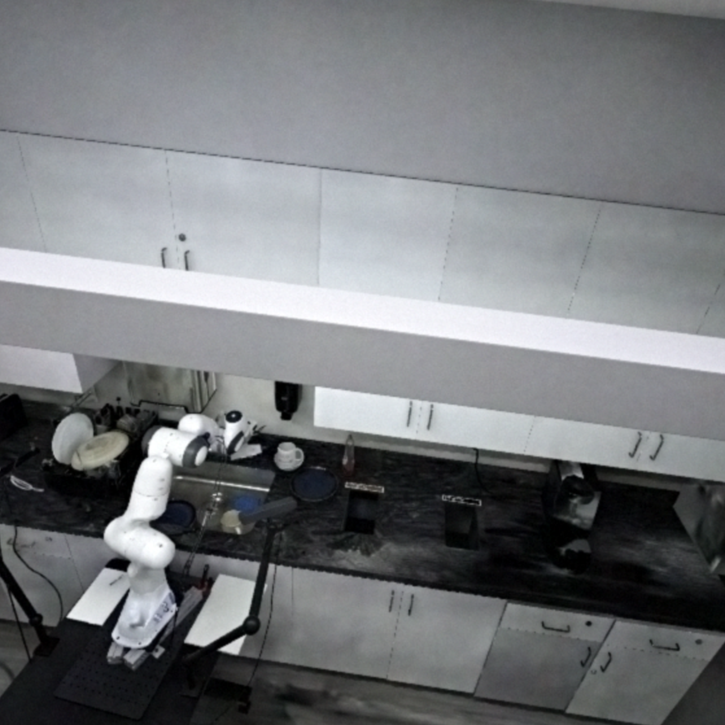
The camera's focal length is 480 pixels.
Query: Who is nearer to the camera, the spot at pixel x=195, y=26 or the cabinet door at pixel x=437, y=621?
Result: spot at pixel x=195, y=26
Query: How far from the spot at pixel x=472, y=139 is the cabinet door at pixel x=437, y=621? Answer in m.
Result: 1.85
Query: Of the spot at pixel x=545, y=615 and the spot at pixel x=540, y=359, which is a longer way from the camera?
Result: spot at pixel x=545, y=615
Query: The spot at pixel x=540, y=359 from the spot at pixel x=545, y=615, distance? Answer in m.
Result: 1.68
Query: Tell me if the spot at pixel x=654, y=293 is nearer to the camera than 2.5 m. (Y/N)
Result: Y
Query: Depth estimate for the spot at pixel x=214, y=101, please. Answer in m.
Result: 1.39
Query: What's the distance between the spot at pixel x=654, y=293 and the spot at pixel x=129, y=161? Answer in m.
Result: 1.71
